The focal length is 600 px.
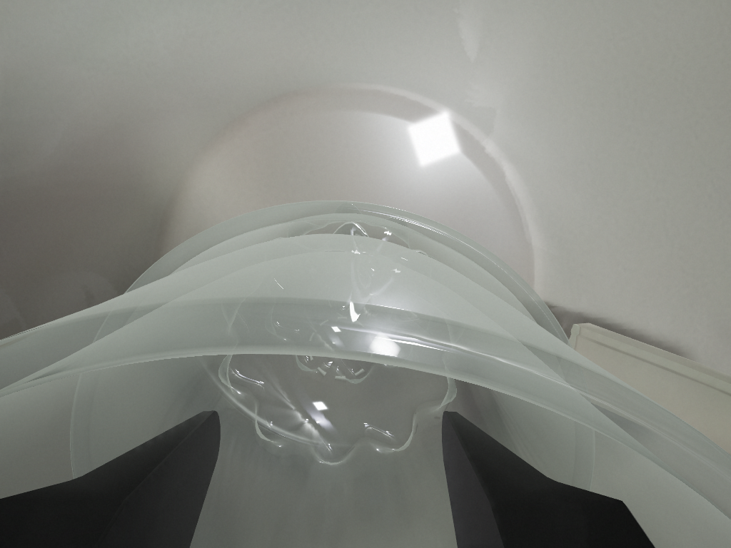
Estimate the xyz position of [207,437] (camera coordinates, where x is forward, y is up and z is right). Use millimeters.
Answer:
(83, -23, -22)

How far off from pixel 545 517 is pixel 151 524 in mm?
39

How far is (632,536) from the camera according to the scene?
0.164ft

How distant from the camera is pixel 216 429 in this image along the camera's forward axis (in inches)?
3.46

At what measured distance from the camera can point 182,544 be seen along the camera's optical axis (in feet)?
0.233

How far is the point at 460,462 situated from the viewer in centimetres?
7.2

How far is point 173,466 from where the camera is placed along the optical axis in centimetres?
6.7

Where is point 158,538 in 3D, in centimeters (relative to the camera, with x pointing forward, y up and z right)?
(6.2, -2.8, -2.2)

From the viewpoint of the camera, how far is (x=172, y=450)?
69 mm

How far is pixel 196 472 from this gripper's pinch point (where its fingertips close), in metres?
0.021

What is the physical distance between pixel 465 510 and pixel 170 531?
0.033 metres

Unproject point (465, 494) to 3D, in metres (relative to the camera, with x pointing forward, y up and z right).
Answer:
(0.068, -0.025, 0.011)

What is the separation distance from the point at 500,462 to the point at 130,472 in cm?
3.9

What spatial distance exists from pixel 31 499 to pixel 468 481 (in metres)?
0.044

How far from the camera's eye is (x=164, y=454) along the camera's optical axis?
6.8 cm

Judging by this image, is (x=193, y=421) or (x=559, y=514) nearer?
(x=559, y=514)

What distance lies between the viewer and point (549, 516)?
52 millimetres

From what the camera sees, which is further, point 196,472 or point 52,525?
point 196,472

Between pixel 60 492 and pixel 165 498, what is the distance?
12 mm

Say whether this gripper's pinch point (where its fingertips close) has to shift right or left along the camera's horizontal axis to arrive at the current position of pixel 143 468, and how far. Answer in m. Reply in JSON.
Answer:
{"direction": "left", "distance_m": 0.018}

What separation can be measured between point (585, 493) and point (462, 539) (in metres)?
0.020

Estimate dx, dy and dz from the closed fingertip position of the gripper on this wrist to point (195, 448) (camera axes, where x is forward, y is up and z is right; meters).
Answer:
(-0.014, 0.002, -0.017)

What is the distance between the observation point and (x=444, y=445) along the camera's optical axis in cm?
8.7
